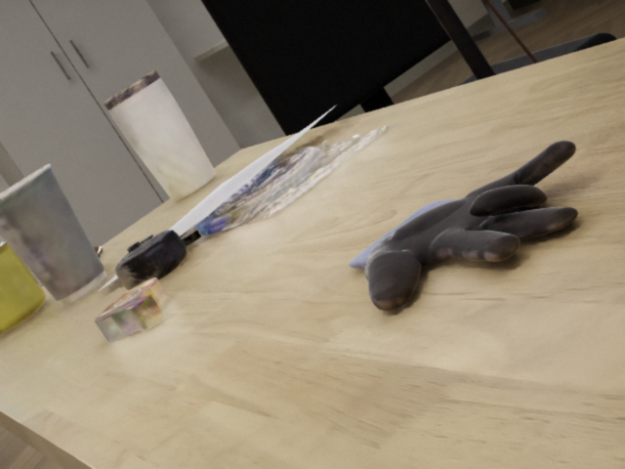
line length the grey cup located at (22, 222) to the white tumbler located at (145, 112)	12.2 inches
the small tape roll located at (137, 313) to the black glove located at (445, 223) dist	13.9 inches
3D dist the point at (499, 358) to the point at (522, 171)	7.1 inches
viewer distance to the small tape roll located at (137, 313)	37.4 inches
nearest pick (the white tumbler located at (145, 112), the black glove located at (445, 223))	The black glove
